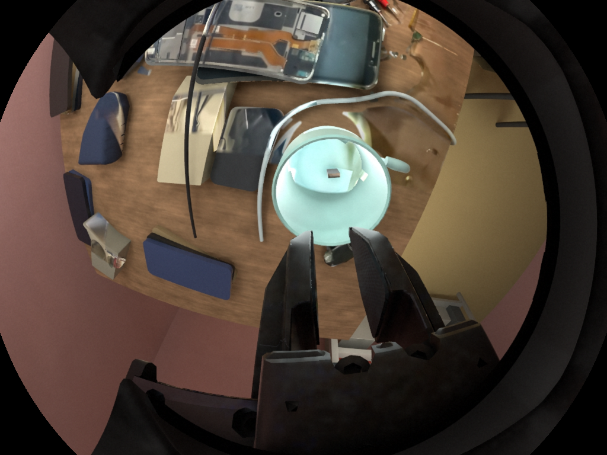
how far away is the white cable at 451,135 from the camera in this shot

19.0 centimetres

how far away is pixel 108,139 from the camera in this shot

17.2 centimetres

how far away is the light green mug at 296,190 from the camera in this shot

22.0 centimetres

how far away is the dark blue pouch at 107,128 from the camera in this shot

16.4 centimetres

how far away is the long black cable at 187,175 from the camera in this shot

17.2 centimetres

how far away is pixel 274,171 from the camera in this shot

23.2 centimetres

